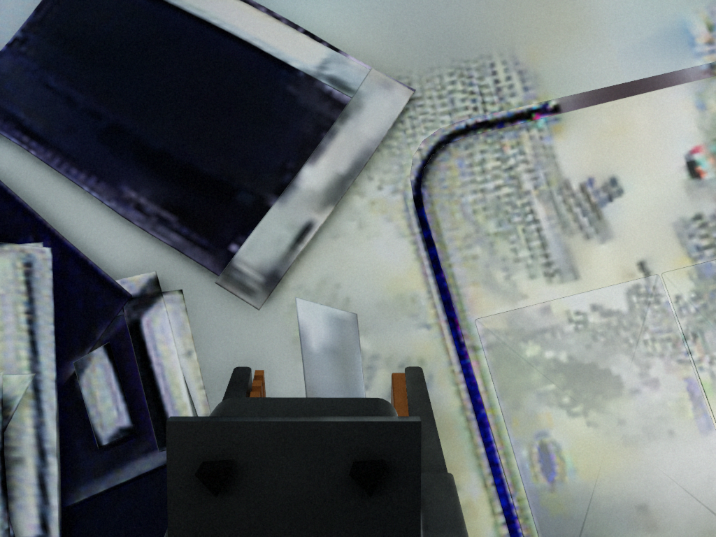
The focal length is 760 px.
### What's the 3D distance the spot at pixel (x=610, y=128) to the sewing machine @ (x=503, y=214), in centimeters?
Approximately 4.0 centimeters.

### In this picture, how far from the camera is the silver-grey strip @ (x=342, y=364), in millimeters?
Roughly 193 millimeters.

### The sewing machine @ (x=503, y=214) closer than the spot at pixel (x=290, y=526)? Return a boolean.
False

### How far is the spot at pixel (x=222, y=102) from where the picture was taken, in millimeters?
Depth: 212 millimeters.

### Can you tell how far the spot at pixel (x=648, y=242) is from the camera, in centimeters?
Its depth is about 20.4 centimeters.

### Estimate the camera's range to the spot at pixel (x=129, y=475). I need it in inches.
It's 7.3 inches away.

